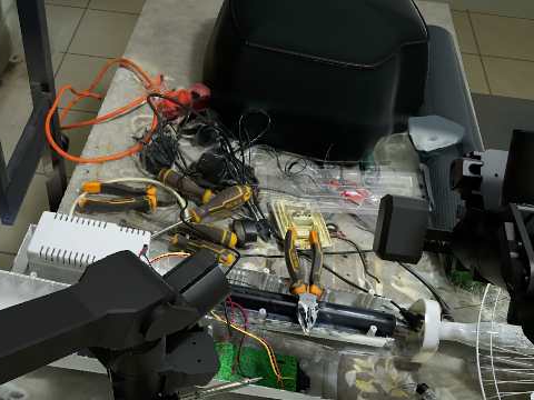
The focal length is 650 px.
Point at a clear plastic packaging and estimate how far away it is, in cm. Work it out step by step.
Pixel: (386, 181)
Opposite edges: (274, 189), (421, 194)
Size in the image = sqrt((421 - 274)^2 + (194 - 189)^2) = 147 px
Real size: about 23.3 cm
Distance from the camera = focal length * real size / size in the image = 650 * 23.3 / 147 = 103.0 cm
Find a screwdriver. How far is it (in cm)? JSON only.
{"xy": [219, 206], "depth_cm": 100.7}
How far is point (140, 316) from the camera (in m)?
0.517
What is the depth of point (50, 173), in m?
1.257
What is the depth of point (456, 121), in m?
1.097
